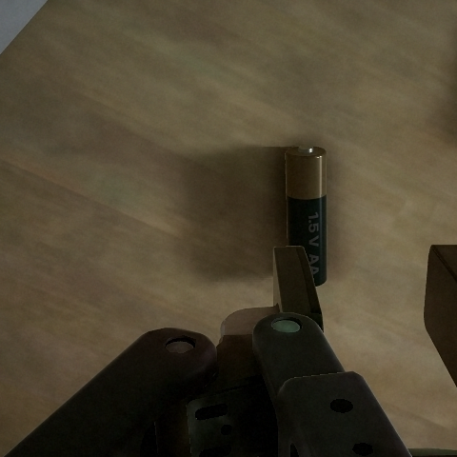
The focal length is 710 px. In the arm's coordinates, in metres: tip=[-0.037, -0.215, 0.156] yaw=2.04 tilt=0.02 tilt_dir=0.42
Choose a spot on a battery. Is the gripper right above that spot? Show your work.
Battery: pixel (305, 197)
Where the gripper would land: (326, 180)
Offset right in the picture ≈ -0.008 m
Offset up in the picture ≈ -0.004 m
Picture right, in the arm's axes = (cos(yaw), sin(yaw)) = (cos(2.04), sin(2.04)) = (-0.452, 0.892)
Picture up, in the arm's axes = (-sin(yaw), cos(yaw)) = (-0.892, -0.452)
Move = offset right × picture right + offset up × picture up = -0.008 × (-0.452, 0.892) + (-0.004) × (-0.892, -0.452) = (0.007, -0.005) m
Goal = tip + move = (-0.037, -0.215) + (0.007, -0.005) = (-0.030, -0.220) m
Distance to move = √(0.007² + (-0.005)²) = 0.009 m
Lined up (within 0.02 m)? 0.009 < 0.02, so yes
